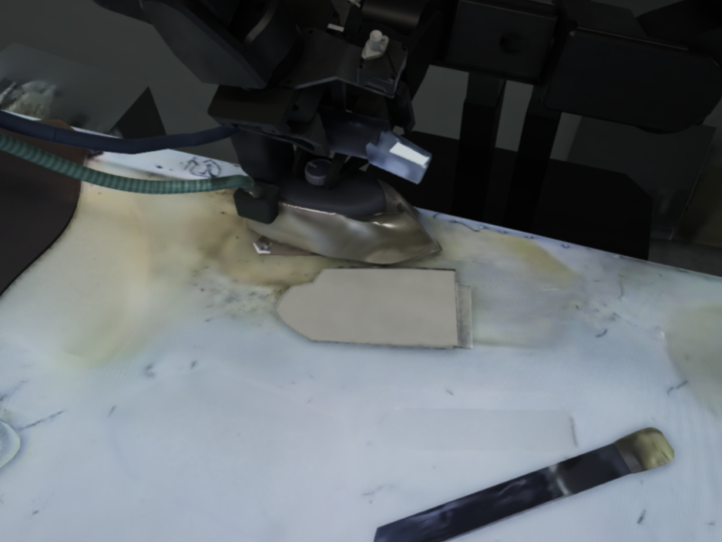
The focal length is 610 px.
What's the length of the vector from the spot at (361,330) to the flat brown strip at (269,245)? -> 5.1 in
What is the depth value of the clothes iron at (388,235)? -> 21.0 in
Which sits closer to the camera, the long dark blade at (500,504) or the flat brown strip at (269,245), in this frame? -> The long dark blade
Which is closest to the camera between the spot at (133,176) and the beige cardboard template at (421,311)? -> The beige cardboard template at (421,311)
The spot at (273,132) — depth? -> 16.4 in
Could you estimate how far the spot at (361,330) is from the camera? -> 19.7 in
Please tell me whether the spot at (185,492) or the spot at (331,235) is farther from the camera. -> The spot at (331,235)
